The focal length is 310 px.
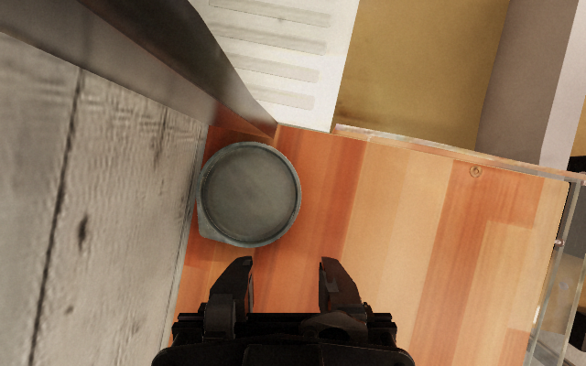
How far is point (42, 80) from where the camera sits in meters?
0.083

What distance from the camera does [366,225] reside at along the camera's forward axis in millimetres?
209

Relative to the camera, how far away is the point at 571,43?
208 millimetres

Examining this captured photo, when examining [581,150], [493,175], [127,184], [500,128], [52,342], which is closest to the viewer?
[52,342]

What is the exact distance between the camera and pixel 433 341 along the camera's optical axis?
210mm

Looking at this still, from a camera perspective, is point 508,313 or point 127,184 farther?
point 508,313

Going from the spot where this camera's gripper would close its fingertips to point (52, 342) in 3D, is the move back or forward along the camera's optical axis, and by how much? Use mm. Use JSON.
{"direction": "back", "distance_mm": 74}

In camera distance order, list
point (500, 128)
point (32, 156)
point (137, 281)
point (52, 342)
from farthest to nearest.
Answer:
1. point (500, 128)
2. point (137, 281)
3. point (52, 342)
4. point (32, 156)

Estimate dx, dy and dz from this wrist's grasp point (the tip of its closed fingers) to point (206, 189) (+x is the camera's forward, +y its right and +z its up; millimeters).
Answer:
(7, -49, 52)

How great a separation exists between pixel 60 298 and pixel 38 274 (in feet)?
0.053

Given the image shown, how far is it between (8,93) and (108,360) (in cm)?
12.8

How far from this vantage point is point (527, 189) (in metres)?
0.202

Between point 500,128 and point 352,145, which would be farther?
point 500,128

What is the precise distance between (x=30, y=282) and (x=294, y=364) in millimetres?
87

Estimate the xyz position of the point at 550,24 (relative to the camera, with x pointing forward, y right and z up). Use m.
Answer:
(0.229, 0.193, 0.119)

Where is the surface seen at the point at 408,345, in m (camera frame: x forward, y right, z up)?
(0.211, 0.080, -0.112)

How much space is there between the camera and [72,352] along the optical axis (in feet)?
0.386

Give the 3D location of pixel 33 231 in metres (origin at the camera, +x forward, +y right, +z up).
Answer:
(0.090, -0.076, -0.014)

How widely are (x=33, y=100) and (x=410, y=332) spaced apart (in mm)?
233

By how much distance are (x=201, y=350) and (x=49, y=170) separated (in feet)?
0.266

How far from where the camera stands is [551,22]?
0.751 feet

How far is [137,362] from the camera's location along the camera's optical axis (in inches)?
6.96

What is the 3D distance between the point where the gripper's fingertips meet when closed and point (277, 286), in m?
0.038

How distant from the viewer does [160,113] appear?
0.481 feet

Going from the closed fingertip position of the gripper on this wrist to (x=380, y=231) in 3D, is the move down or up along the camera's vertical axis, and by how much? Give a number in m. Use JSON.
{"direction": "up", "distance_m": 0.024}

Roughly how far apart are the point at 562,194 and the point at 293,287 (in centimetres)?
18.9
